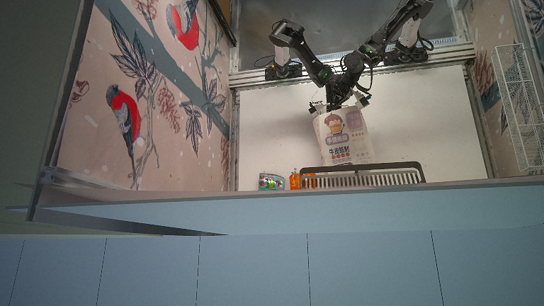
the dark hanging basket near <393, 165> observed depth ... 101 centimetres.
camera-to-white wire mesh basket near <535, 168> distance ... 94 centimetres.
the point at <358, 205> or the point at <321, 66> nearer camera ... The point at <358, 205>.
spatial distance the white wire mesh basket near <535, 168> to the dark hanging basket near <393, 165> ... 42 centimetres.
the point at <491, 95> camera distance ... 132 centimetres.
